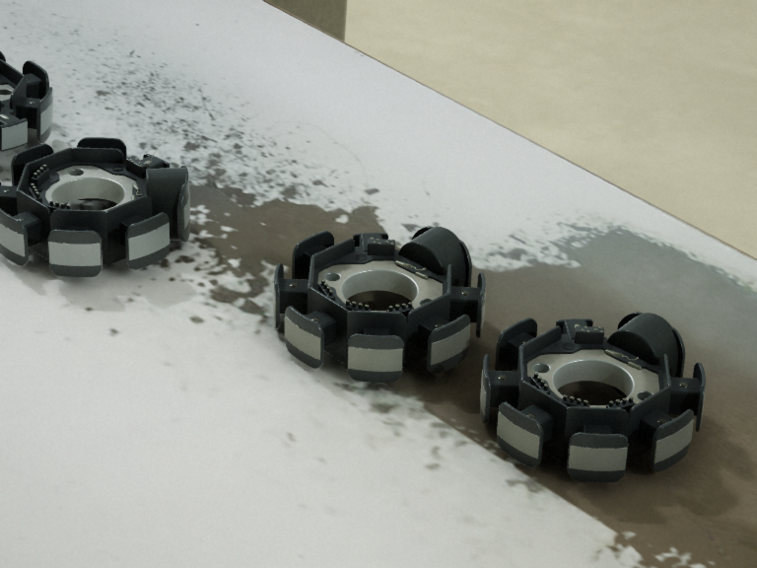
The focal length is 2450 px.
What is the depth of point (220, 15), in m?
1.233
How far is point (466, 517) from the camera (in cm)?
87.9
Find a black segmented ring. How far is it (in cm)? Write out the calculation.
Pixel: (547, 417)
Edge pixels: (480, 404), (704, 392)
Size in pixels = √((704 - 480)² + (404 - 392)²) = 224 px
Physical size ≈ 8.5 cm
Distance = focal length × physical size / size in pixels = 2450 × 8.5 / 224 = 93.0 cm
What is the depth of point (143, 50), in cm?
119.1
